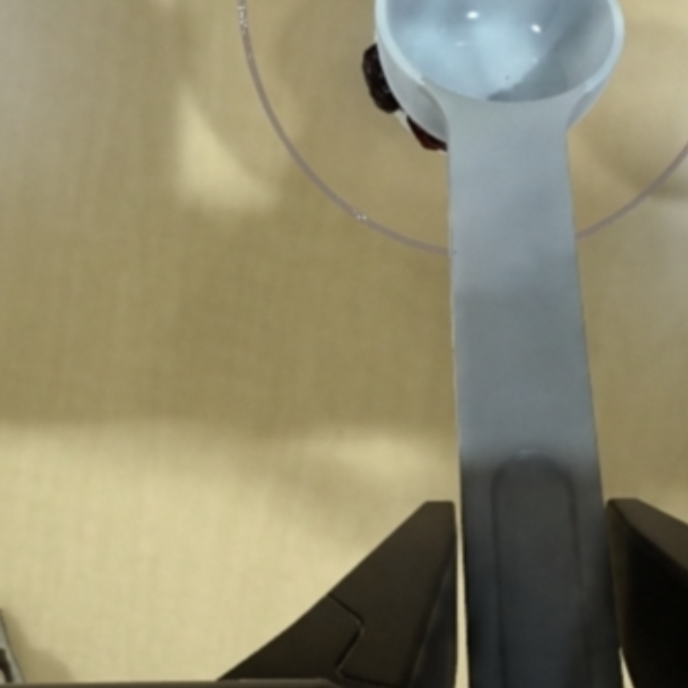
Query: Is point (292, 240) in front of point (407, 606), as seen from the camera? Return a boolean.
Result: False
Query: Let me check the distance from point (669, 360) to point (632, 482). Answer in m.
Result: 0.039 meters
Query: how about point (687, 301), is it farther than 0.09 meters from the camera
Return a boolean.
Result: True
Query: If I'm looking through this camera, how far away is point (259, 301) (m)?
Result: 0.230 meters
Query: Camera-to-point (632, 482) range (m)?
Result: 0.225 meters
